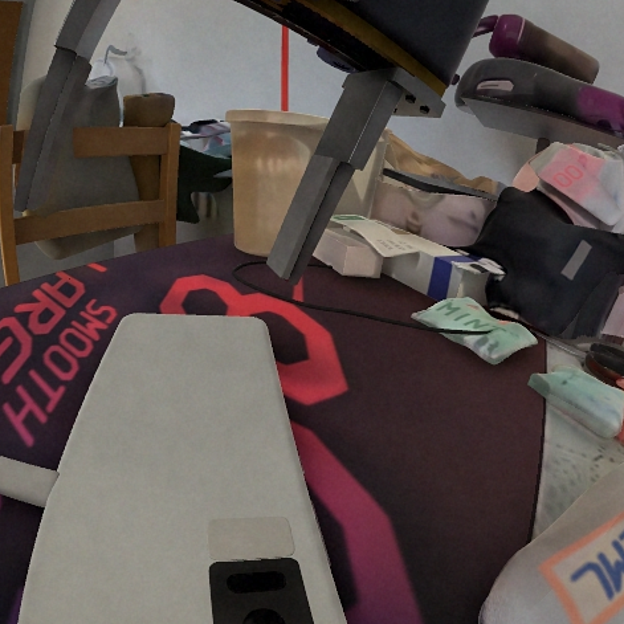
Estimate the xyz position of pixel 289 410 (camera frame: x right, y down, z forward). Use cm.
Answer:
(-0.9, 3.7, 13.7)

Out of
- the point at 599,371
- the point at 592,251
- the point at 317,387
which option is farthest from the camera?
the point at 592,251

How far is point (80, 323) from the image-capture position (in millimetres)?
167

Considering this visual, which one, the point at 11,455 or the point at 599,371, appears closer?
the point at 11,455

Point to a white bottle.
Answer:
(557,600)

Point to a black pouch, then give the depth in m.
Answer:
(547, 292), 0.225 m

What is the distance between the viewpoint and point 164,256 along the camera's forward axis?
0.276 meters

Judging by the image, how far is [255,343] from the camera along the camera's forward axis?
159 millimetres

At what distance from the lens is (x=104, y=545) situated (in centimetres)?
6.5

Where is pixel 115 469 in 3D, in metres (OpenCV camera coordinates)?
(-0.054, 0.043, 0.086)

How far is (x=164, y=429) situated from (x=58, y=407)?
4.9cm

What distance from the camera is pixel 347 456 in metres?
0.118

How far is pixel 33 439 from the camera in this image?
0.316ft

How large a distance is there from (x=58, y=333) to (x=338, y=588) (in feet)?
0.542

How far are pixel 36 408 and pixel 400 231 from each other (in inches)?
11.99

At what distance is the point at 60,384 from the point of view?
124 mm

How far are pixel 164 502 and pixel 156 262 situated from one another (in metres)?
0.213

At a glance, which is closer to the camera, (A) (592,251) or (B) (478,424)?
(B) (478,424)

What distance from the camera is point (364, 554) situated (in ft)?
0.276

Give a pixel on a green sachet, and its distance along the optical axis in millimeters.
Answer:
[559, 392], 152 millimeters

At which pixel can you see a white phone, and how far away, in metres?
[146,514], 0.076 metres
